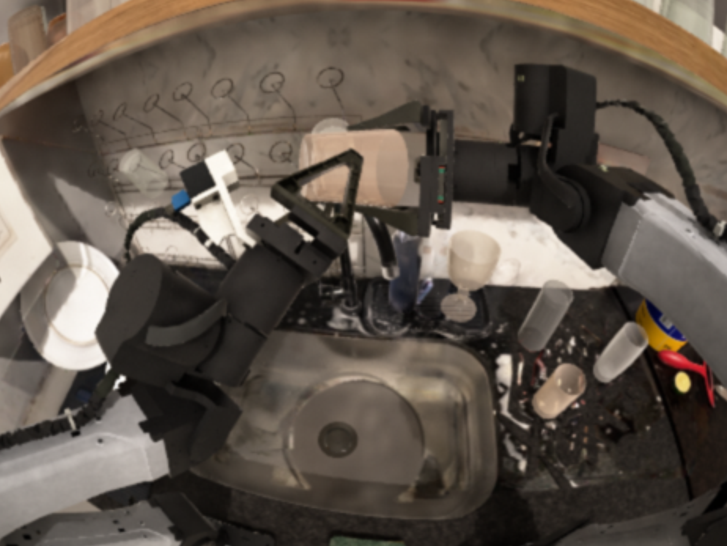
distance from camera to the empty translucent glass @ x=619, y=350 (centimetres)?
=> 44.0 cm
Which one is closer up, the black tray @ x=433, y=290 or the surface at x=556, y=474?
=> the surface at x=556, y=474
Does the surface at x=121, y=477 lie farther from the camera than the surface at x=458, y=394? Answer yes or no.
=> no
need distance the black tray @ x=433, y=290 to the empty translucent glass @ x=619, y=350
[centimetres]
=> 41.5 cm
Is the surface at x=428, y=197 nearer to the point the photo was taken from than the surface at x=422, y=329? Answer yes or no.
=> yes
